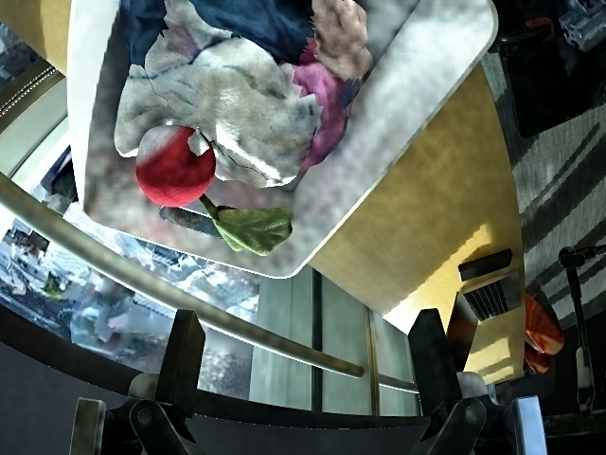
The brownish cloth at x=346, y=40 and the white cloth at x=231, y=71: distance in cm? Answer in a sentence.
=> The brownish cloth at x=346, y=40 and the white cloth at x=231, y=71 sit about 12.8 cm from each other.
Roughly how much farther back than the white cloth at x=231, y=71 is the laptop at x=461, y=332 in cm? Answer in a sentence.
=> Measured from the camera, the laptop at x=461, y=332 sits behind the white cloth at x=231, y=71 by 60.1 cm.
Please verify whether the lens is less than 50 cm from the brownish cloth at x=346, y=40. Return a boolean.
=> true
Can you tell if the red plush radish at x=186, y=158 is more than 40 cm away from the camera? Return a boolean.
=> false
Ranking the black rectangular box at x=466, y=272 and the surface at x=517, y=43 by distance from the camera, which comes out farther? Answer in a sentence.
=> Comparing the black rectangular box at x=466, y=272 with the surface at x=517, y=43, the object at greater depth is the black rectangular box at x=466, y=272.
